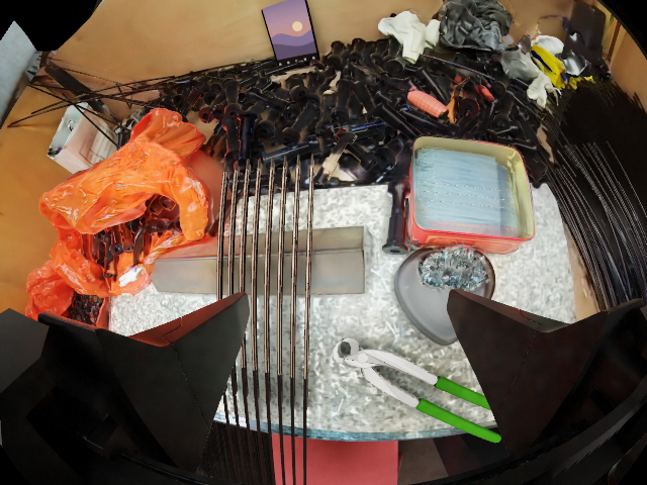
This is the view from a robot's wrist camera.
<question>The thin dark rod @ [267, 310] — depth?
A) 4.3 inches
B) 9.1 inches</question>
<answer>B</answer>
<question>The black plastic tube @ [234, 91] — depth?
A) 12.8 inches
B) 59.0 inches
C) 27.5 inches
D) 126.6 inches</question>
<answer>A</answer>
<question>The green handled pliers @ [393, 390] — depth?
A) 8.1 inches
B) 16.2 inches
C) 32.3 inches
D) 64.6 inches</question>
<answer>A</answer>
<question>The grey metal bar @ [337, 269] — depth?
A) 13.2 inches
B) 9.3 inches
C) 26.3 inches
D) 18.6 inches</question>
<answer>B</answer>
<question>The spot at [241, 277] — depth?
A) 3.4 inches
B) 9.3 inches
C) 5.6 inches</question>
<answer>B</answer>
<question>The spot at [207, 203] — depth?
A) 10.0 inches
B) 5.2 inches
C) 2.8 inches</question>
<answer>A</answer>
